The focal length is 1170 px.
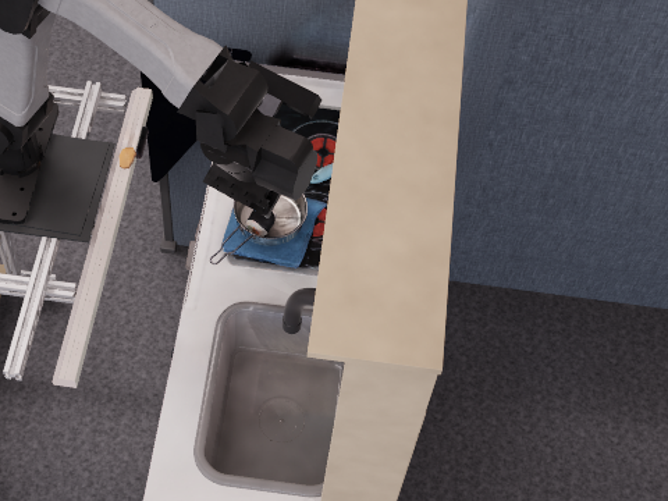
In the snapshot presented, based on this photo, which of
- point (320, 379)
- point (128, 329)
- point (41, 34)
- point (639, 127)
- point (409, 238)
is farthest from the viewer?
point (128, 329)

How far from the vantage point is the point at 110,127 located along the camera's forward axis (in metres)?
2.41

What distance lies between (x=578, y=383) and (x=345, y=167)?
1.23 m

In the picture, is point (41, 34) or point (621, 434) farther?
point (621, 434)

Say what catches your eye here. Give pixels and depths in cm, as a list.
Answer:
- blue cloth (290, 256): 151.5 cm

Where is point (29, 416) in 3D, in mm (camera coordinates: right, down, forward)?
(-538, 294, 2065)

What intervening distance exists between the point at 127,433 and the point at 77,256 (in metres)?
0.38

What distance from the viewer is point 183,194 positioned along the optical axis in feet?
6.95

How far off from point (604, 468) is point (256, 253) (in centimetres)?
90.4

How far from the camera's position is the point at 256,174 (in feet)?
4.11

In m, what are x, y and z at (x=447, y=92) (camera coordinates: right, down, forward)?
(0.109, -0.152, 1.131)

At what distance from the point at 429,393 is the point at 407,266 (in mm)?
114

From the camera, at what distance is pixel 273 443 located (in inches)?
57.35

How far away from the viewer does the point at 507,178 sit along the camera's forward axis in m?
1.98

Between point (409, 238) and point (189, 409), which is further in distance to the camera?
point (189, 409)

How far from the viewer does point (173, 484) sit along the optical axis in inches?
53.26

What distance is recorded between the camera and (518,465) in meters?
2.08

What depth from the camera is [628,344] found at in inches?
87.76
